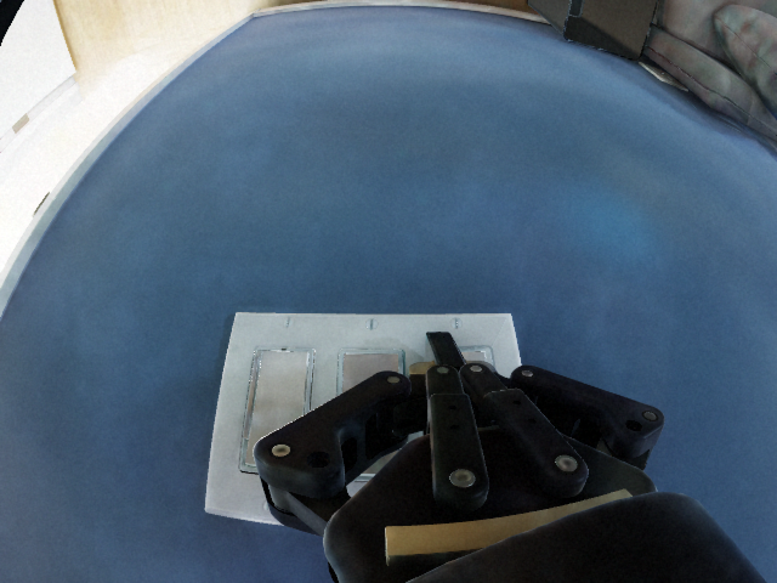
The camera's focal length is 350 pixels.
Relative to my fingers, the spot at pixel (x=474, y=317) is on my right.
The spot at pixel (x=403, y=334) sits 2 centimeters from the gripper's fingertips.
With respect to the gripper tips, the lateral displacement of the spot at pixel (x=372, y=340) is 3 centimeters left.
